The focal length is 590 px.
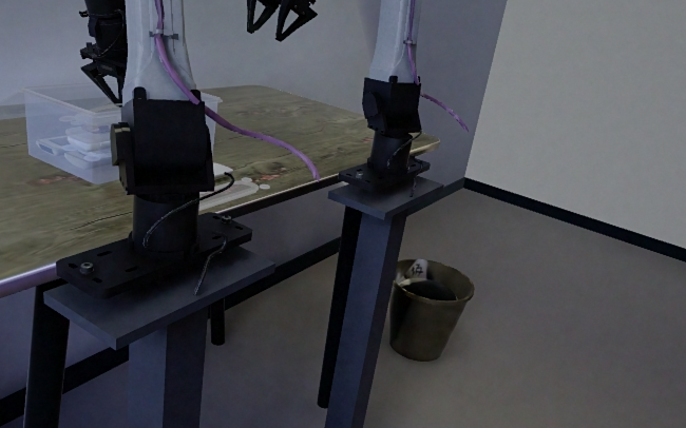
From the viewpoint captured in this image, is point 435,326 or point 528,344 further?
point 528,344

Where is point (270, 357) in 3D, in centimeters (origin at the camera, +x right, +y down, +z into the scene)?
(-21.1, 42.2, 174.2)

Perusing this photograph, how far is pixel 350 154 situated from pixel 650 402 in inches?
52.54

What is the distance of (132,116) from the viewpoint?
544 mm

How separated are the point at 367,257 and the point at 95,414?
872mm

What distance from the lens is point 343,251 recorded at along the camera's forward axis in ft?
4.43

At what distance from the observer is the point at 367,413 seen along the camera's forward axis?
1.58 metres

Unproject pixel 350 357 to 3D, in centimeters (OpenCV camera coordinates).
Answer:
(1.5, 26.2, 107.7)

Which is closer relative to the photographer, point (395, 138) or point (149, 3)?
point (149, 3)

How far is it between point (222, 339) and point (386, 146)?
104.9cm

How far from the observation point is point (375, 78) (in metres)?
0.92

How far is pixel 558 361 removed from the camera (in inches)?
76.98

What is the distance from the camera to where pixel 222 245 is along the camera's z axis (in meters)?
0.63

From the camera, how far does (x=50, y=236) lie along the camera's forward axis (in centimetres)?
67.9

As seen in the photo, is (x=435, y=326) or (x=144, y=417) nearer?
(x=144, y=417)

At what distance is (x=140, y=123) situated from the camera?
0.54 metres

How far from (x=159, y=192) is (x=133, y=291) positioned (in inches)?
3.96
